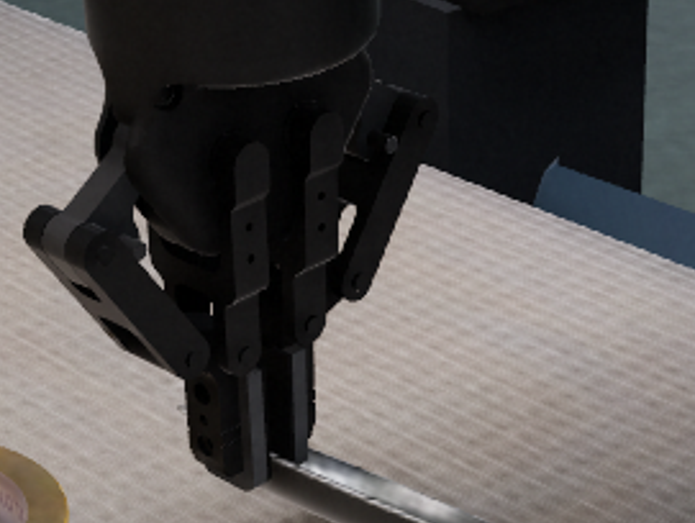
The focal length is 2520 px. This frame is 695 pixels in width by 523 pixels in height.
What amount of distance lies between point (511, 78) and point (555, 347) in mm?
383

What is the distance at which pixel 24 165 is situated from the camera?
3.521ft

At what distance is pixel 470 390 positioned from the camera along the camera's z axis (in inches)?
34.94

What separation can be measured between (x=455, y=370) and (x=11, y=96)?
330mm

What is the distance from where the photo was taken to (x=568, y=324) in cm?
93.1

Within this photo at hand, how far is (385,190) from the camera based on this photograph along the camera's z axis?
68.3cm

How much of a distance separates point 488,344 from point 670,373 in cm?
6.7

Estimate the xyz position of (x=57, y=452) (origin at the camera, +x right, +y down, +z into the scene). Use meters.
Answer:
(-0.099, 0.065, 0.854)

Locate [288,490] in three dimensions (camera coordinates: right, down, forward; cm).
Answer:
(-1.6, 6.3, 69.3)

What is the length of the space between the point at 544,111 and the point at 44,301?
1.372 feet

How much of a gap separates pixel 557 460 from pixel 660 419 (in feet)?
0.15

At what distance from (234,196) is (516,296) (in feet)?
1.10

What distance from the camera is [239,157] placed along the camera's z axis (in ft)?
2.06

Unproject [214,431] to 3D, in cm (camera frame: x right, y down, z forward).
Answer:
(-3.6, 4.6, 67.4)

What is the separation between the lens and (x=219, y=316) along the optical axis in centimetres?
65.4

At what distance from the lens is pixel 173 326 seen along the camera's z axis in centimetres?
64.0

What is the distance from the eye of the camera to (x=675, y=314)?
0.94 m

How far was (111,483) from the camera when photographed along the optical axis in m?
0.83
